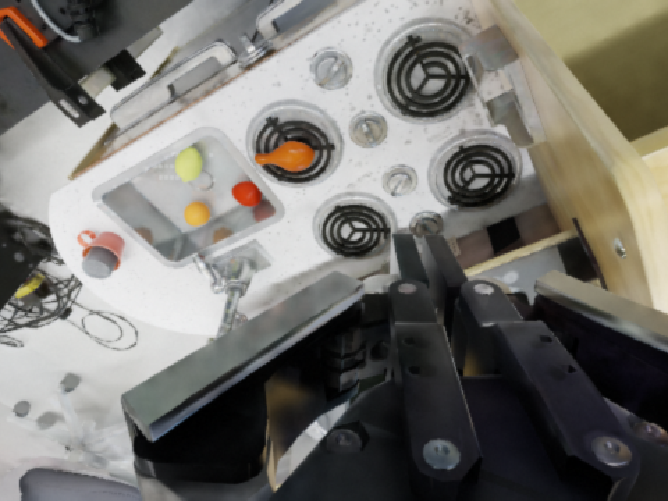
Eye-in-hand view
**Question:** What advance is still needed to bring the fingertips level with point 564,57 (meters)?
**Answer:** 0.289 meters or so.

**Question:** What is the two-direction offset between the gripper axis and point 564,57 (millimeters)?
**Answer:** You'd move 169 millimeters to the right and 42 millimeters up.

